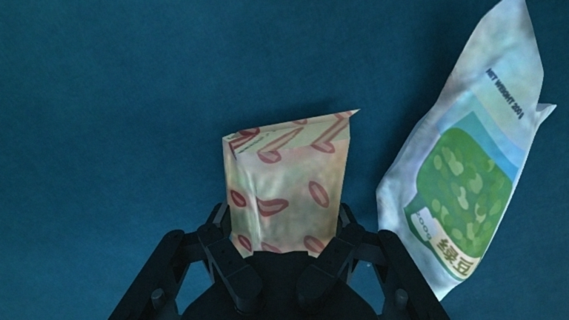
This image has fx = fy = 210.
The point at x=495, y=42 appears at a camera distance of 119mm.
The estimated depth of the point at x=381, y=295 from the camera is 246mm.
The z-distance from the camera to the point at x=61, y=134 is 177mm.
The distance of the point at x=476, y=150 from the point at x=381, y=295 is about 205mm.
Ranking the point at x=521, y=5 and the point at x=303, y=298 by depth, the farther comes out as the point at x=521, y=5.
The estimated depth of the point at x=476, y=150 from the camera is 126mm.
